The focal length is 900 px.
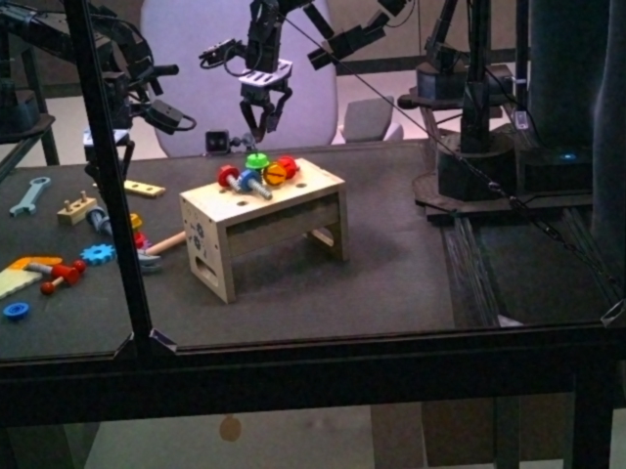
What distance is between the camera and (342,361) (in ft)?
3.625

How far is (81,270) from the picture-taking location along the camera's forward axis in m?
1.362

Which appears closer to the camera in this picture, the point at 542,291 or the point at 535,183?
the point at 542,291

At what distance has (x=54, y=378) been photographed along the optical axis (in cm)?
112.7

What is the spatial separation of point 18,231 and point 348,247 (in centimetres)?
59.8

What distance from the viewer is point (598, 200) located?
1246 mm

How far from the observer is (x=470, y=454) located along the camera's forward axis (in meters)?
2.017

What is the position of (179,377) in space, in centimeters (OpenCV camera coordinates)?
(-16.6, 17.8, 111.9)

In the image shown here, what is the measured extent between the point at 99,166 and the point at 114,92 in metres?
0.316

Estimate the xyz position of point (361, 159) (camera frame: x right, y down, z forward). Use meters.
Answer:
(0.092, -0.142, 1.706)

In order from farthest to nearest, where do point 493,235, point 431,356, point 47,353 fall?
point 493,235, point 47,353, point 431,356

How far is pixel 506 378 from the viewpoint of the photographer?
1.144 m

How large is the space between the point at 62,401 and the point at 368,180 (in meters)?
0.687

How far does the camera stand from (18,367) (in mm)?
1127

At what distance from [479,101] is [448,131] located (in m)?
0.430

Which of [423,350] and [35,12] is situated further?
[35,12]

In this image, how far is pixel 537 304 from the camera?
1.182m
